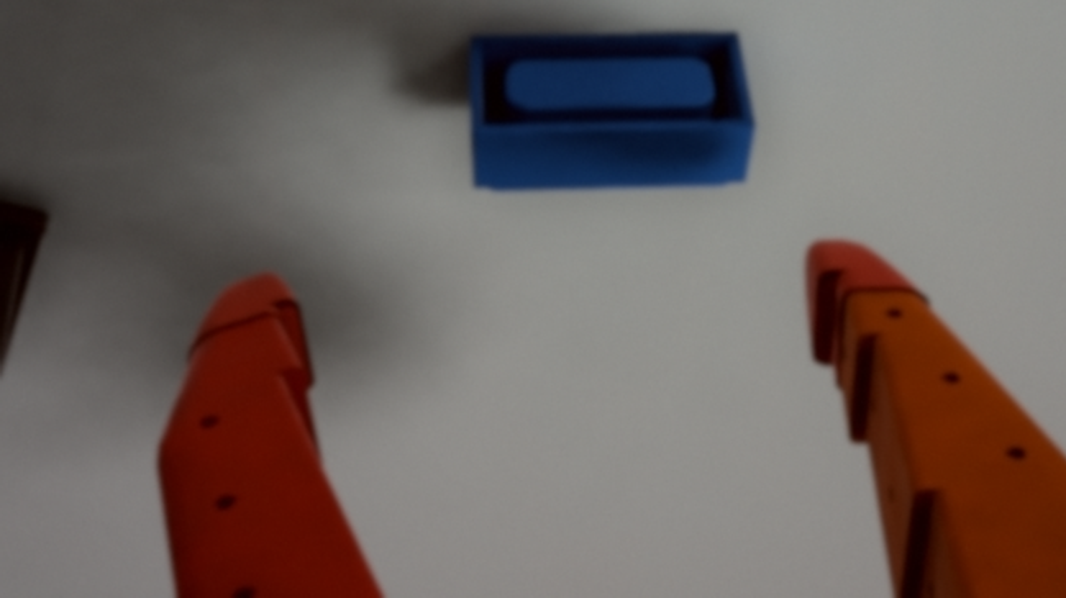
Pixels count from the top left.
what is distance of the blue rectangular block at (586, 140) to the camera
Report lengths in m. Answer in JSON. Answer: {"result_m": 0.157}
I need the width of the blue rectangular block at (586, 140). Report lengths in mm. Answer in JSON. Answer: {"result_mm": 19}
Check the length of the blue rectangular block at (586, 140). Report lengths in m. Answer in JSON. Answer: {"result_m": 0.032}
